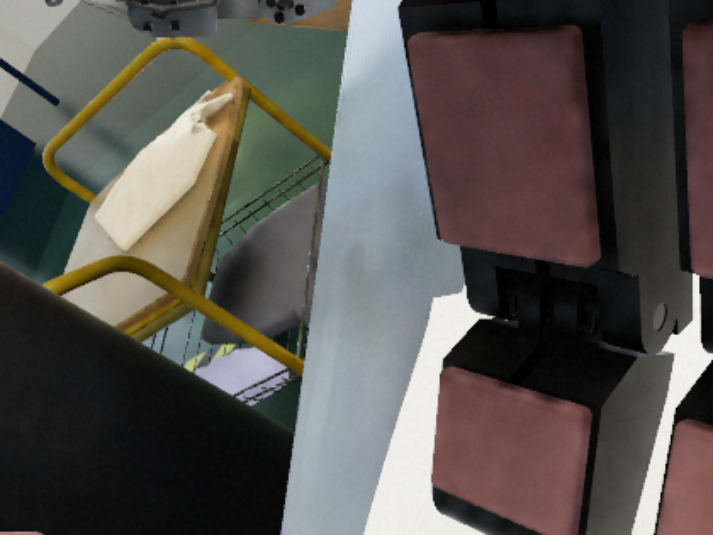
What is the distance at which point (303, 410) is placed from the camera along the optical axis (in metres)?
0.39

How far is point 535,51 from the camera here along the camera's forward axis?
0.317 feet

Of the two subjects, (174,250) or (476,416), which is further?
(174,250)

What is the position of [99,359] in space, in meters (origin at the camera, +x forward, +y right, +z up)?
(0.509, -0.157, -0.056)

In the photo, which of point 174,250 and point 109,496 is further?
point 174,250

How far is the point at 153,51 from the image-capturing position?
1421 millimetres

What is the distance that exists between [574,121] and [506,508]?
55 mm

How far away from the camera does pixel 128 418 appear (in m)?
0.51

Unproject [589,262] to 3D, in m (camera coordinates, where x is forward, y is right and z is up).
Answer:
(0.105, 0.028, 0.001)

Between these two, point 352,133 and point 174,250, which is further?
point 174,250

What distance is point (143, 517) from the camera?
1.663 ft

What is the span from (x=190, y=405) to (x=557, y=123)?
1.580 feet

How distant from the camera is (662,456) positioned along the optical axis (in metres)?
0.23

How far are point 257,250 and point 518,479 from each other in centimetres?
146.8

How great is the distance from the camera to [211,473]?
537 mm

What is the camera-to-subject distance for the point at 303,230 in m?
1.51

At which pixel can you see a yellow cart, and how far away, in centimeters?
(92,270), 103.8 centimeters

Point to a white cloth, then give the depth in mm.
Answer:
(190,146), 1373 mm

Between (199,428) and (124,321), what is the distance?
73.9 cm
